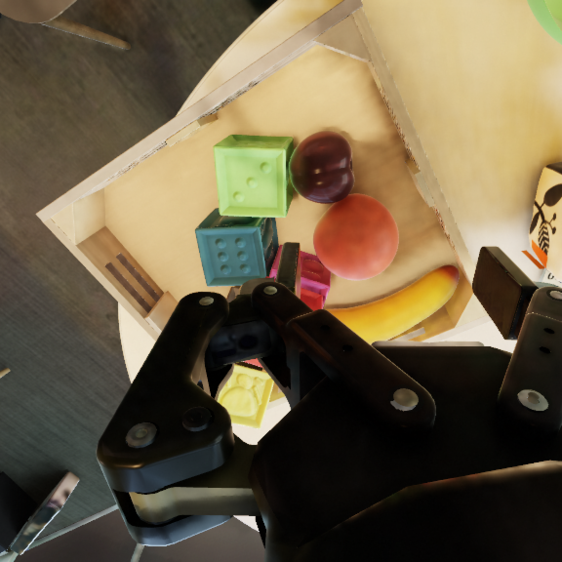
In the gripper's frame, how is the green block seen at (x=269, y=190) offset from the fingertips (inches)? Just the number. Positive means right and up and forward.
(-2.7, -0.4, 5.7)
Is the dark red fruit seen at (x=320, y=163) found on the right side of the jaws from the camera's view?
No
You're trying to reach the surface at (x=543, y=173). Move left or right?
right
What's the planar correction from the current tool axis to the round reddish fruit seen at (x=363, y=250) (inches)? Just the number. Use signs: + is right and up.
(0.2, -2.0)
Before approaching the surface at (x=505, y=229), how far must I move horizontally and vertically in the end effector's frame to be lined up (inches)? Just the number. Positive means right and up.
(5.8, -2.4)
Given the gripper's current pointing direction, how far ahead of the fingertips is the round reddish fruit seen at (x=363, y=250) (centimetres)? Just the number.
12.1
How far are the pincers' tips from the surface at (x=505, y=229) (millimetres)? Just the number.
249
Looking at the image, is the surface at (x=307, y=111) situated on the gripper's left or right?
left
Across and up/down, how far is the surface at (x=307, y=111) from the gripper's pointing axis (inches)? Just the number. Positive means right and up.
(-1.6, 1.7)
